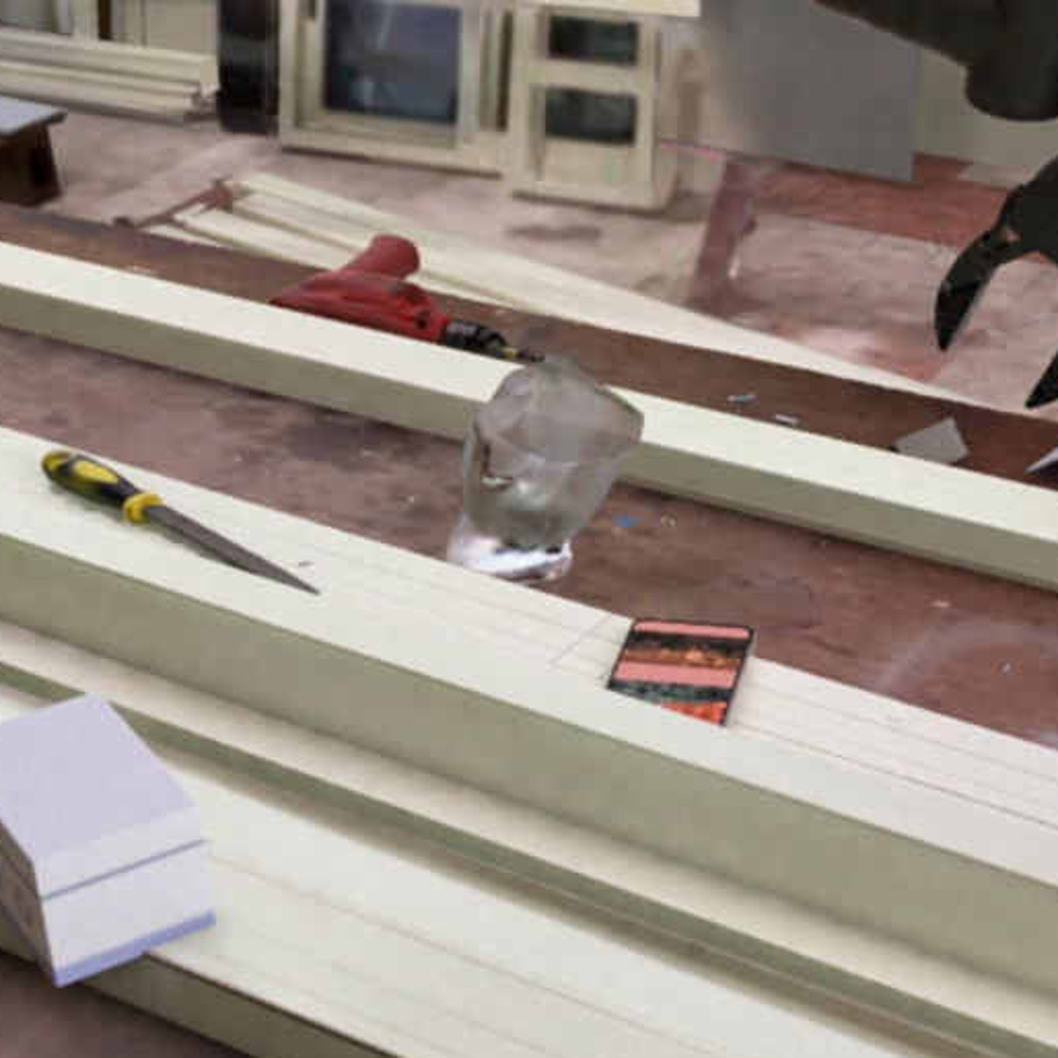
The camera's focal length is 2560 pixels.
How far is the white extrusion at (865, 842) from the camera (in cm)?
132.5
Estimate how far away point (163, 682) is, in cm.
148.3
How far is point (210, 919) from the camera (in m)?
1.281
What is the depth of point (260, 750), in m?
1.423
